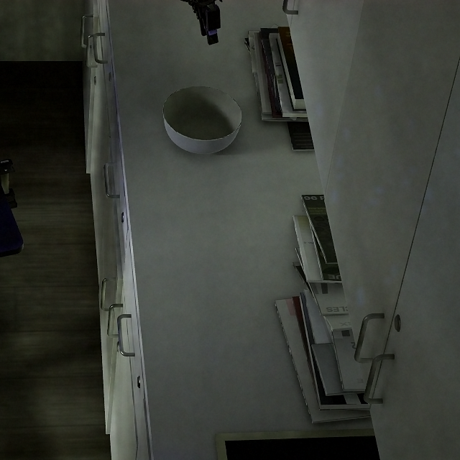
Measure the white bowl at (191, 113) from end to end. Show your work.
Physical span ≈ 16.8 cm
Edge pixels: (163, 120), (242, 120)
Apparent span = 242 - 163 = 79 px
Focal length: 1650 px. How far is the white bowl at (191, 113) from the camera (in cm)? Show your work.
Distance from the camera = focal length * physical span / apparent span = 1650 * 16.8 / 79 = 350.9 cm
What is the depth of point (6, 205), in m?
3.44
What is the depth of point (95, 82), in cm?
426.9
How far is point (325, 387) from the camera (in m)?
3.04
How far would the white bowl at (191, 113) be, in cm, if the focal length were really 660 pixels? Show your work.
Distance from the camera = focal length * physical span / apparent span = 660 * 16.8 / 79 = 140.4 cm
